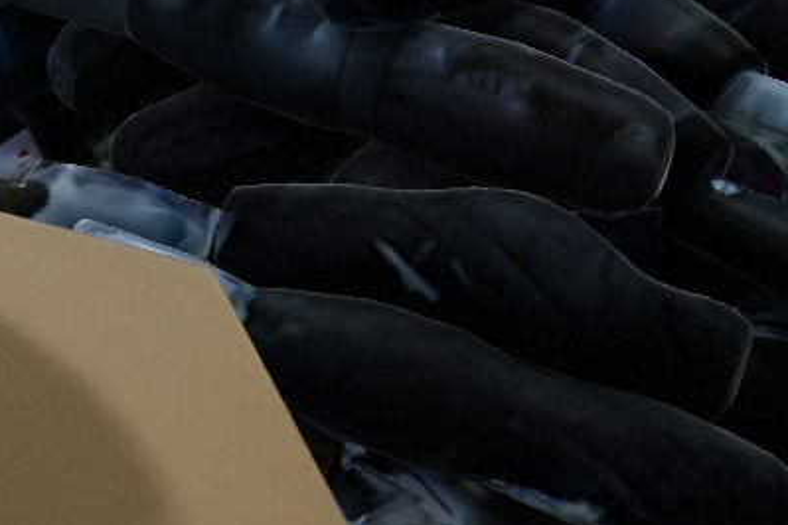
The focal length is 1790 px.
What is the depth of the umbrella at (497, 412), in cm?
67.8
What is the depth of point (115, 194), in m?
0.75
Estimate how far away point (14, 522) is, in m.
0.42
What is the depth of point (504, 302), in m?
0.67
